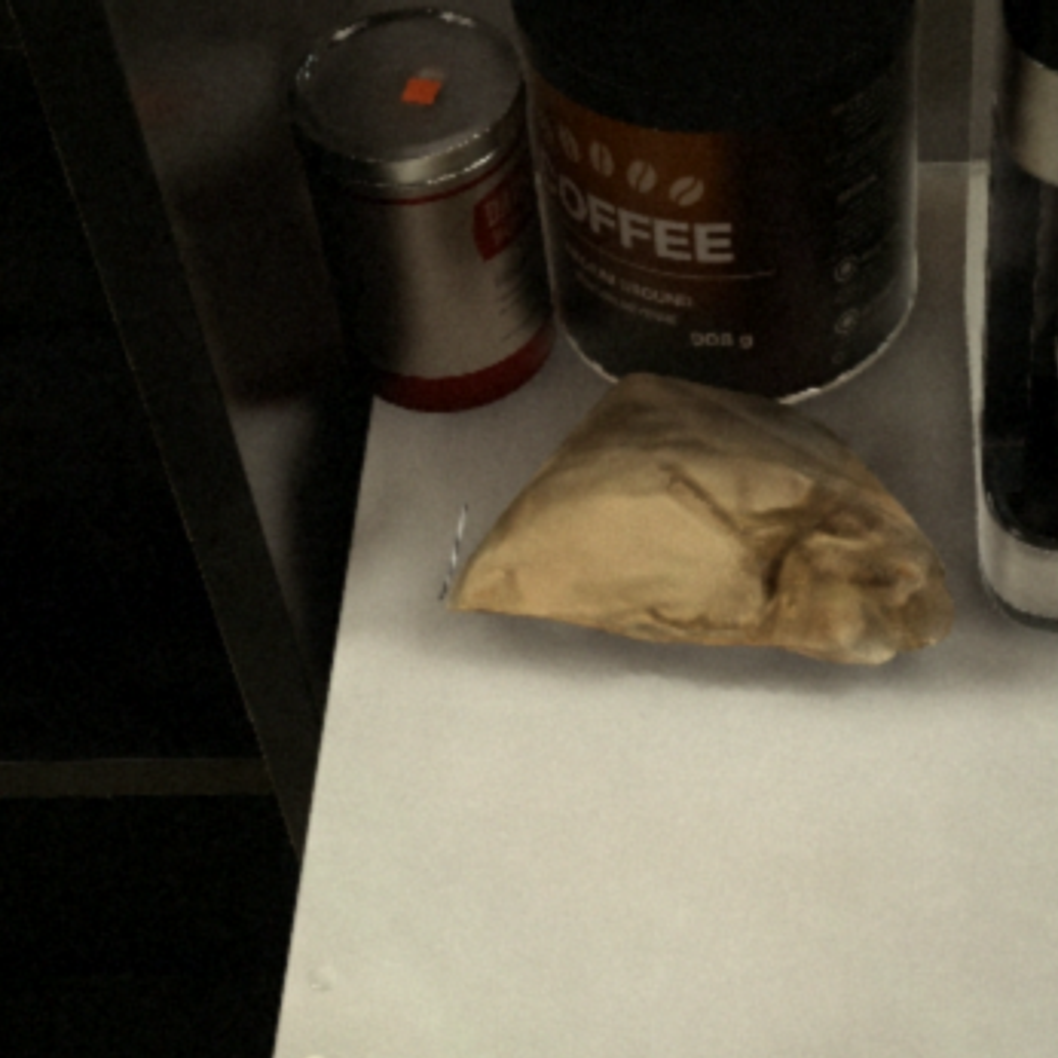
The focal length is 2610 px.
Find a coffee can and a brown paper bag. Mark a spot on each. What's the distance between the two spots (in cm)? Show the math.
Coffee can: pixel (726, 285), depth ≈ 101.8 cm
Brown paper bag: pixel (668, 539), depth ≈ 96.1 cm
Gap across the image ≈ 10.2 cm
Depth gap = 101.8 − 96.1 = 5.7 cm
Straight-line distance = √(gap across the image² + depth gap²) = √(10.2² + 5.7²) = 11.7 cm
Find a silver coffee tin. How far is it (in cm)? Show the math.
Location: (420, 337)
Edges: (333, 290), (547, 255)
Size in pixels = √((547 − 333)² + (290 − 255)²) = 217 px
Actual size ≈ 8.8 cm
Depth = focal length × actual size ÷ size in pixels = 2610 × 8.8 ÷ 217 = 105.8 cm
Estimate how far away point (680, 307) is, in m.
1.032
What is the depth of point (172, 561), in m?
1.213
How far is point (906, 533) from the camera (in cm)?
96.2
